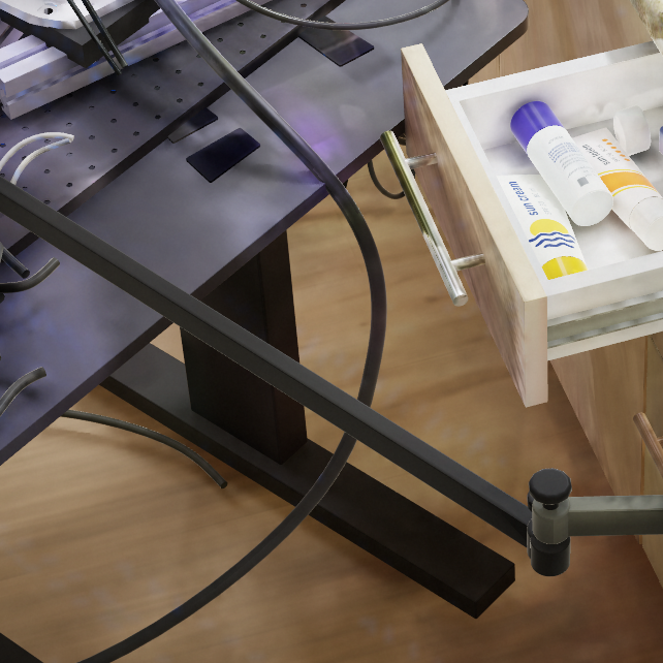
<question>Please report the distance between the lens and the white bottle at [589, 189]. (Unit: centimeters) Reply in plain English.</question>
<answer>Measured from the camera, the white bottle at [589, 189] is 220 cm away.</answer>
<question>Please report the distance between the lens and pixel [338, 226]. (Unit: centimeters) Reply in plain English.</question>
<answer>Measured from the camera, pixel [338, 226] is 327 cm away.</answer>
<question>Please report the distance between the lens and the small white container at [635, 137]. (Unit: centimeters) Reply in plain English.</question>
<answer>Measured from the camera, the small white container at [635, 137] is 227 cm away.</answer>
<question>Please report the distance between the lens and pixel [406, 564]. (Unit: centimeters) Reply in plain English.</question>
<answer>Measured from the camera, pixel [406, 564] is 285 cm away.</answer>
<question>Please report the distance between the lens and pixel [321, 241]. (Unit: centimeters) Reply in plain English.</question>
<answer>Measured from the camera, pixel [321, 241] is 325 cm away.</answer>
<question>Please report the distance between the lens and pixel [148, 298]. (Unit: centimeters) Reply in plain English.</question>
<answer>Measured from the camera, pixel [148, 298] is 194 cm away.</answer>
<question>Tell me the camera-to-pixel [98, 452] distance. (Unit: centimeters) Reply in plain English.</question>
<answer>Along the camera's viewing axis, pixel [98, 452] is 304 cm out.</answer>
